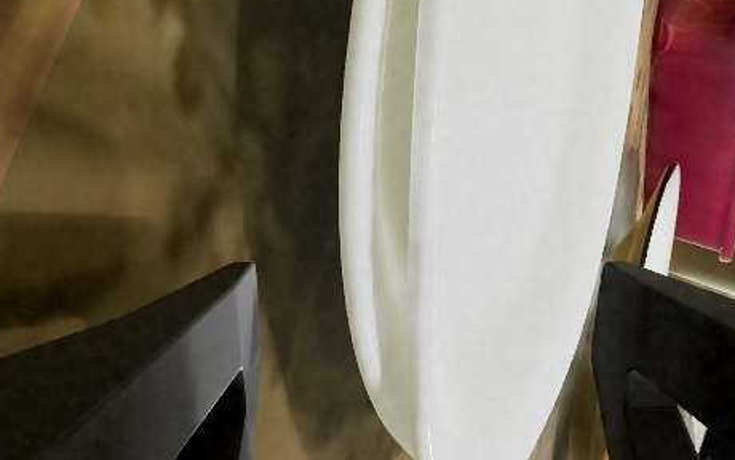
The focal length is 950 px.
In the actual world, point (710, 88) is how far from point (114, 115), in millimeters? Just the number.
559
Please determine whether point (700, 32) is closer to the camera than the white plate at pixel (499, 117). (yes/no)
no
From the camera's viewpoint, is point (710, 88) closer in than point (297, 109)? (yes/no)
no
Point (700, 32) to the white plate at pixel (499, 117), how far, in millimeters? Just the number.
410
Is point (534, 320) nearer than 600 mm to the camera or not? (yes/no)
yes
